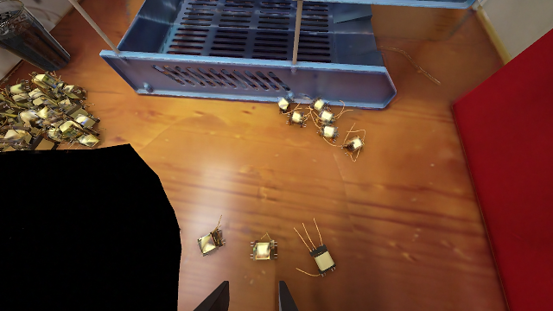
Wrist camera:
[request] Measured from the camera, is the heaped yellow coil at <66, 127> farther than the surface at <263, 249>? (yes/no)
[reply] yes
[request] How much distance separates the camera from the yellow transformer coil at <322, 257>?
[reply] 0.161 metres
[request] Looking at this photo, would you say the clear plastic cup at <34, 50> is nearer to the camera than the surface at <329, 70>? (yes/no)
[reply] no
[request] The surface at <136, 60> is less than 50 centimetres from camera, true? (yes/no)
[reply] yes
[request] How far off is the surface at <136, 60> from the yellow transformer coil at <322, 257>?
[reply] 0.282 metres
